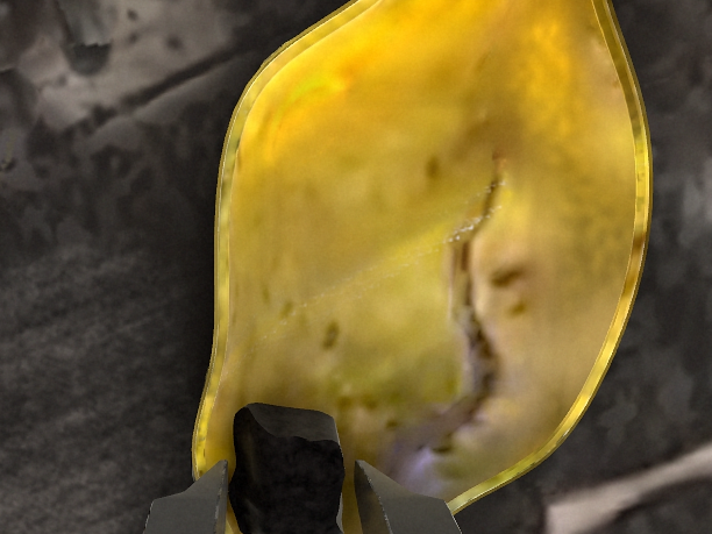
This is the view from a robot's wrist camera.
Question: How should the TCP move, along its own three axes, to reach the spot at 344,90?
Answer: The TCP reaches the spot at 344,90 after a tool-frame translation of 1.1 cm right, 8.6 cm up and 0.5 cm forward.

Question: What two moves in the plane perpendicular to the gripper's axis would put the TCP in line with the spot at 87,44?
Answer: The gripper should go 4.5 cm left and 9.6 cm up.

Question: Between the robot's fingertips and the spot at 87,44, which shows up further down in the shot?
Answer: In the shot, the robot's fingertips appear further down.

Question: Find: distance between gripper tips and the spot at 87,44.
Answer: Around 10.7 cm to the spot at 87,44.

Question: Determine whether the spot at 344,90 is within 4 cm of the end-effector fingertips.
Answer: no

